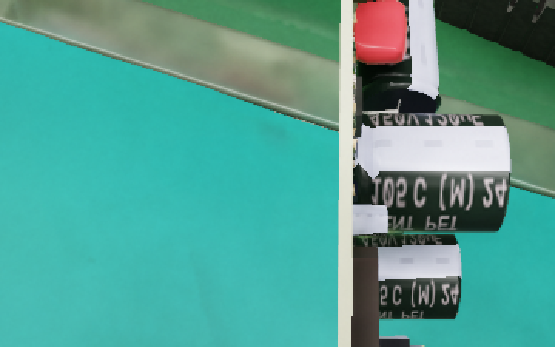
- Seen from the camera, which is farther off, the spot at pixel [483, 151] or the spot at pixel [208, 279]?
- The spot at pixel [208, 279].
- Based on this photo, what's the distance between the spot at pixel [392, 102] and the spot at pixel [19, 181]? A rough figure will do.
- 21 cm.
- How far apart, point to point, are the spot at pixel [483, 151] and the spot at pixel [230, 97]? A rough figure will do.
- 20 cm.
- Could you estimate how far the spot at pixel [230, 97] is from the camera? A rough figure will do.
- 32 cm.
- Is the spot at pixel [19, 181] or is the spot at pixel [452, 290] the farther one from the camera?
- The spot at pixel [19, 181].
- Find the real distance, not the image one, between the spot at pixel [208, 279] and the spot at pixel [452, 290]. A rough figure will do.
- 14 cm.
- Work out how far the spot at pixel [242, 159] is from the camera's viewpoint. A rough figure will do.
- 31 cm.
